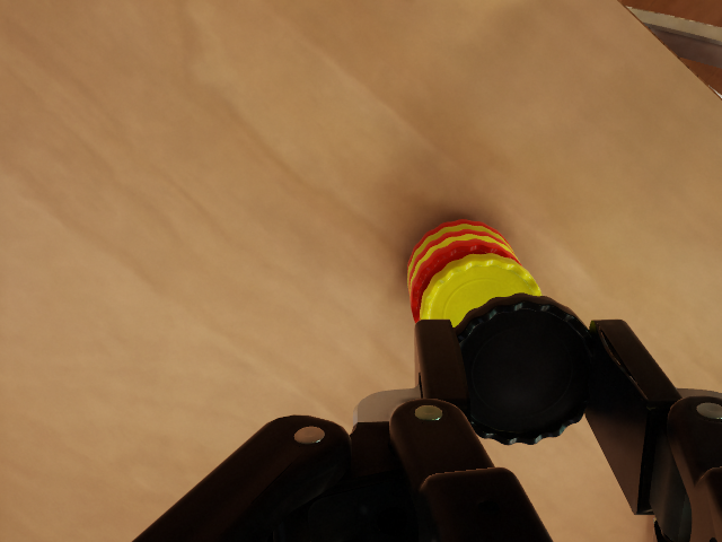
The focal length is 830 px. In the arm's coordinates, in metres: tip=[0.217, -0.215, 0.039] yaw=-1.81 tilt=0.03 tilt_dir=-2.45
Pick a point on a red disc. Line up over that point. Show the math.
Red disc: at (481, 233)
Going straight down, the gripper lands at: (483, 286)
Gap right in the image ≈ 0.002 m
Gap up in the image ≈ 0.008 m
Image right, in the arm's axes = (cos(yaw), sin(yaw)) = (cos(-1.81), sin(-1.81)) = (-0.237, -0.972)
Image up, in the arm's axes = (-sin(yaw), cos(yaw)) = (0.972, -0.237)
Move = gap right × image right + gap up × image up = 0.002 × (-0.237, -0.972) + 0.008 × (0.972, -0.237) = (0.007, -0.004) m
New position = tip + move = (0.217, -0.215) + (0.007, -0.004) = (0.224, -0.219) m
Distance to move = √(0.007² + (-0.004)²) = 0.008 m
Lined up to begin with (within 0.02 m)? 0.008 < 0.02, so yes
